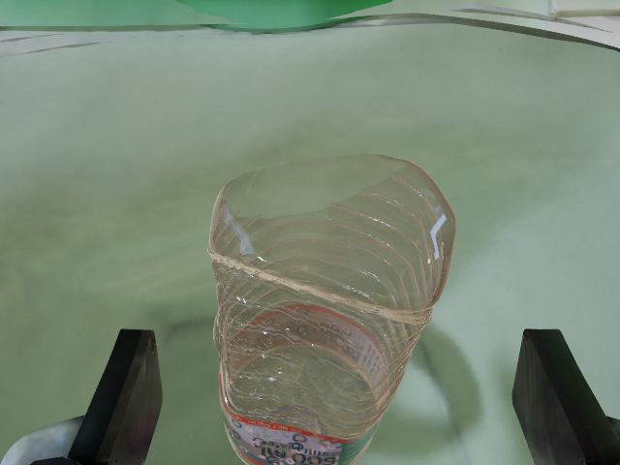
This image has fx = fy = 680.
Comparing the point at (x=581, y=446) with the point at (x=392, y=455), the object at greater depth is the point at (x=392, y=455).
The front-to-back separation from the point at (x=530, y=382) back to the point at (x=465, y=221) is 11.6 cm.
The point at (x=604, y=211) appears at a camera distance of 19.3 cm.
